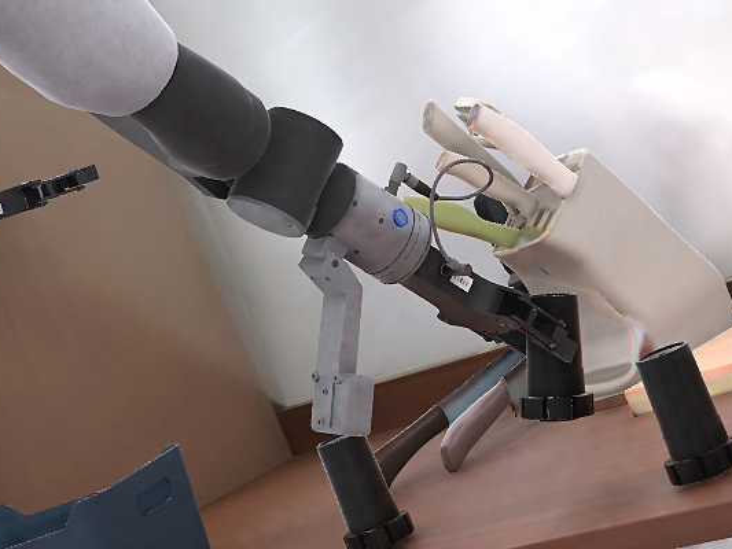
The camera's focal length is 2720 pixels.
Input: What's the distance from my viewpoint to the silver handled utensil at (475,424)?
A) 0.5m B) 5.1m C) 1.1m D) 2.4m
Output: D
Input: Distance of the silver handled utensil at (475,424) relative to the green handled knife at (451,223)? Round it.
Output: 0.2m.
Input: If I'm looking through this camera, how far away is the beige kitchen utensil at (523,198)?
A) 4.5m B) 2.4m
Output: B
